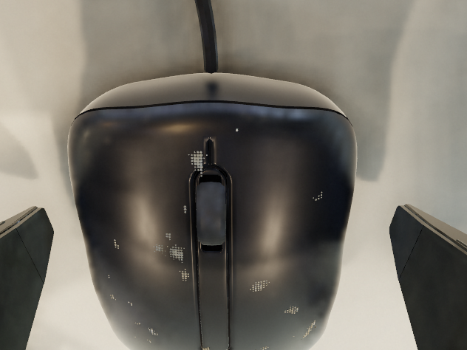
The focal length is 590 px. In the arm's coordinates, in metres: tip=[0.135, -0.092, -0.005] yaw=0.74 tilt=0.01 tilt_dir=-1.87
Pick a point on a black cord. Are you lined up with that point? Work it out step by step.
Black cord: at (204, 7)
Spot straight below the gripper: (221, 157)
Gap right in the picture ≈ -0.002 m
Gap up in the picture ≈ 0.051 m
Picture right, in the arm's axes = (cos(yaw), sin(yaw)) = (cos(0.74), sin(0.74)) = (0.738, 0.674)
Picture up, in the arm's axes = (-sin(yaw), cos(yaw)) = (-0.674, 0.738)
Move = gap right × picture right + gap up × picture up = -0.002 × (0.738, 0.674) + 0.051 × (-0.674, 0.738) = (-0.036, 0.036) m
Goal = tip + move = (0.135, -0.092) + (-0.036, 0.036) = (0.099, -0.056) m
Length of the move = √((-0.036)² + 0.036²) = 0.051 m
Lined up (within 0.02 m)? 0.051 ≥ 0.02, so no
